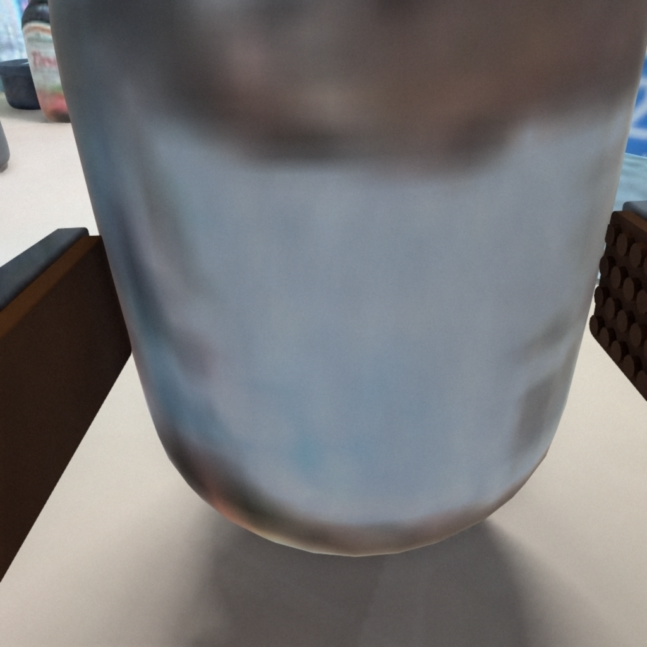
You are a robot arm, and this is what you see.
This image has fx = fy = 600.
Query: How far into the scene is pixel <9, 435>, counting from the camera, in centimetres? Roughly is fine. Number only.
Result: 6
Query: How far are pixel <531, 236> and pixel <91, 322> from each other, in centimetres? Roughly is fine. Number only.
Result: 6
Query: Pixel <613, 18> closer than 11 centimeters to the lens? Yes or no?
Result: Yes
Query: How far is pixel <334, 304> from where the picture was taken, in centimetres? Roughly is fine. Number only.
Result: 7
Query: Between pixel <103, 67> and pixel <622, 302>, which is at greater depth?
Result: pixel <622, 302>
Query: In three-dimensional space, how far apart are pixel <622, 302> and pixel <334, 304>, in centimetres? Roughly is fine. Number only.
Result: 4
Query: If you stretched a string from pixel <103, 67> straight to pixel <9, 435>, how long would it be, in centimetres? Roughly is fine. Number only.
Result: 4
